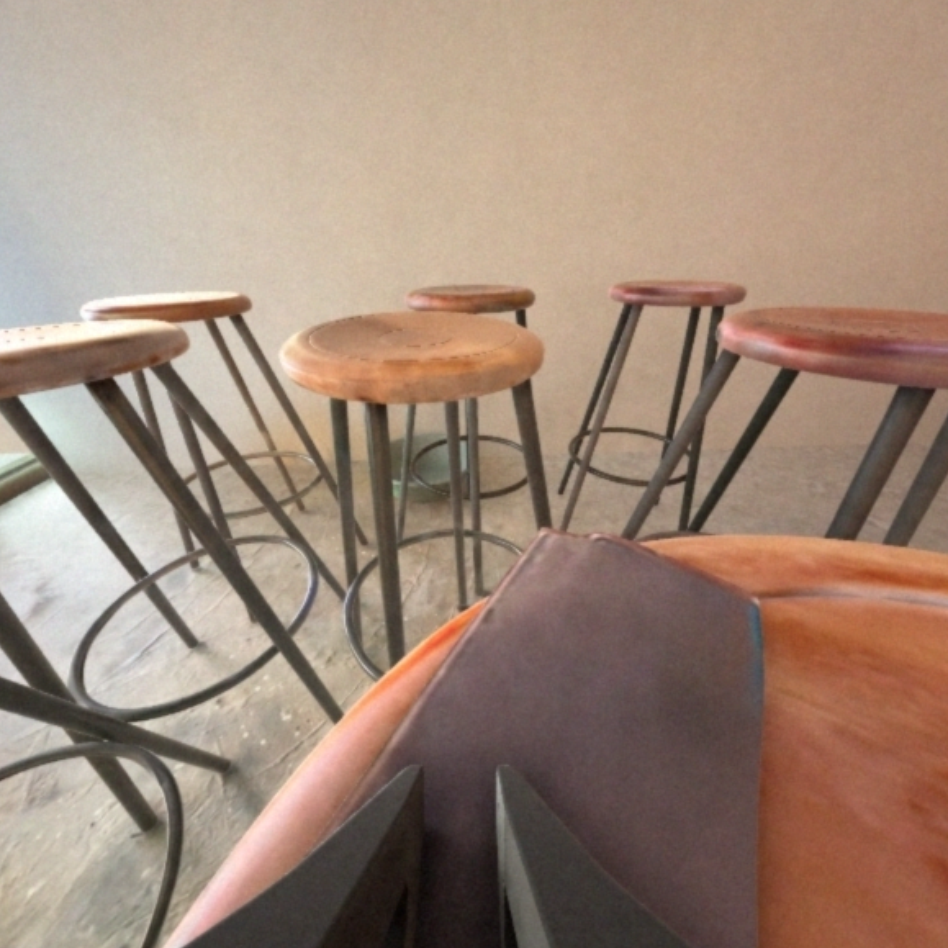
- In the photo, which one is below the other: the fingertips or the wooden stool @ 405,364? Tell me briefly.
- In the photo, the fingertips are below the wooden stool @ 405,364.
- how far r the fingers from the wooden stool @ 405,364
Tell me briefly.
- approx 0.322 m
